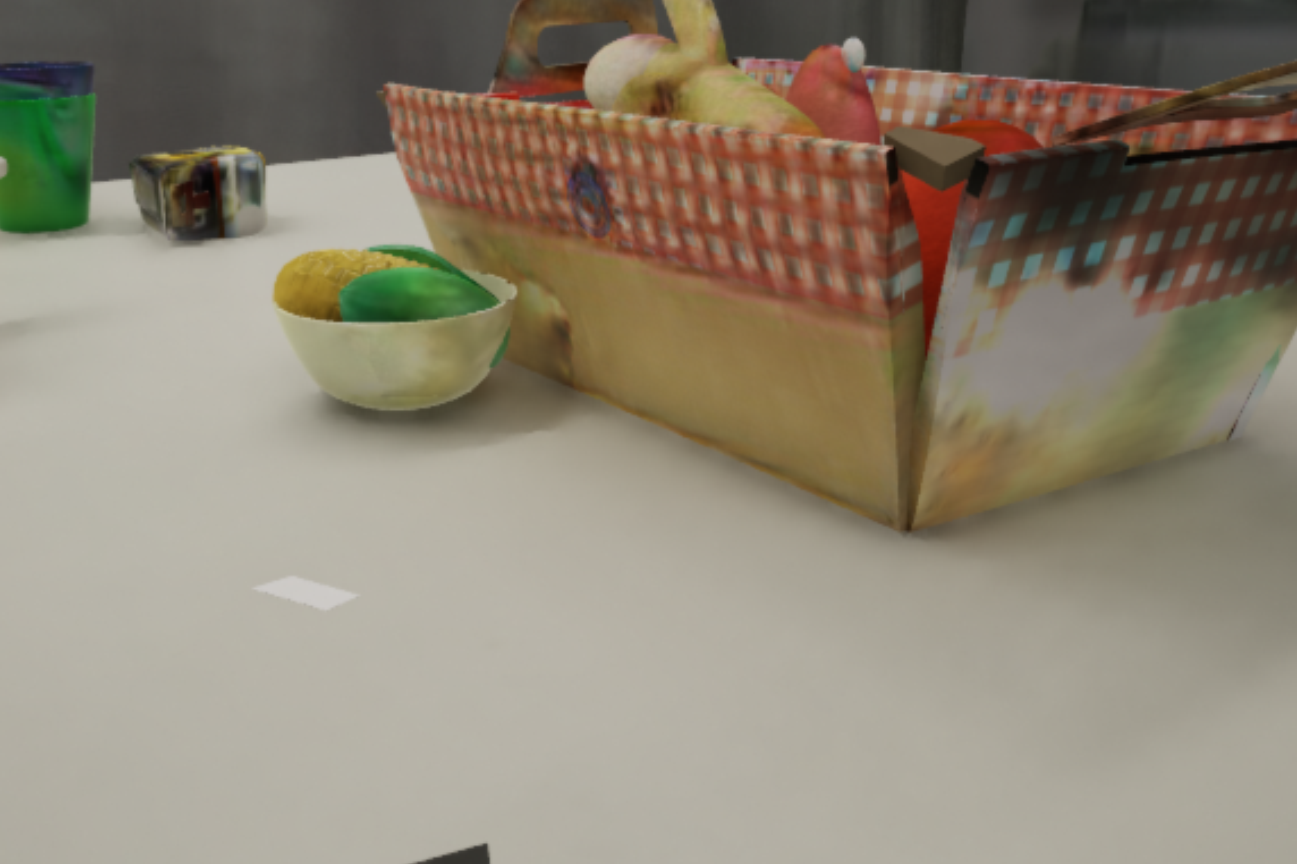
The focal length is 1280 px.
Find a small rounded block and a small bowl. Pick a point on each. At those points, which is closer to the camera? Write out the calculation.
Small rounded block: pixel (209, 200), depth ≈ 72.7 cm
Small bowl: pixel (366, 368), depth ≈ 40.3 cm
Compare the depths: 40.3 < 72.7
Closer: small bowl
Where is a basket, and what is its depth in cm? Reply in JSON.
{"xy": [1098, 327], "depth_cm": 31.9}
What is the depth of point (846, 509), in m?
0.341
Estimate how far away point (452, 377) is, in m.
0.411
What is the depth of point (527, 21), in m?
0.507
